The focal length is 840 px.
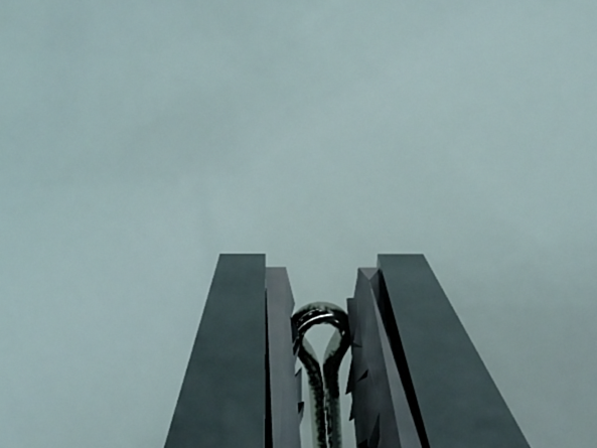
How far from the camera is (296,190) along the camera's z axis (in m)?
0.17

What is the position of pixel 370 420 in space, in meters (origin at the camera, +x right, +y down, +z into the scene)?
(0.006, 0.015, 0.064)

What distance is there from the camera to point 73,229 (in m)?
0.17

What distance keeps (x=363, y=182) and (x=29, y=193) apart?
68mm

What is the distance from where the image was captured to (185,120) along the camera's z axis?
0.563 feet

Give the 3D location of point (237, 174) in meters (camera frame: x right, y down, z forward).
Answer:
(-0.012, -0.010, 0.170)

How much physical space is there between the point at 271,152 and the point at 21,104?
0.05m

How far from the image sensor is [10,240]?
0.556 feet

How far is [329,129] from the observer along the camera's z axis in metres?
0.17

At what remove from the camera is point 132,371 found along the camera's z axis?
0.17m

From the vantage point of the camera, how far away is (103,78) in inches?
6.82

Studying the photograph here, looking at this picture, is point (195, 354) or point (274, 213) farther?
point (274, 213)

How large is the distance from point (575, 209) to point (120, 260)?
0.298ft

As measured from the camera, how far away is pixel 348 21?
0.17 m

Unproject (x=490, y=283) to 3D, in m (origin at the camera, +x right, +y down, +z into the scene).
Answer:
(0.038, 0.012, 0.166)

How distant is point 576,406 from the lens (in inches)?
6.39

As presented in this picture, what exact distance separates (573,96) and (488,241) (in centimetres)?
3.4

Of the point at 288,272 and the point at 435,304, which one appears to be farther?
the point at 288,272

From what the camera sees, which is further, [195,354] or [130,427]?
[130,427]

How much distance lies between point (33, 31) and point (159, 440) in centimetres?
8.8

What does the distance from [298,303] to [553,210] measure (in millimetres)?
53
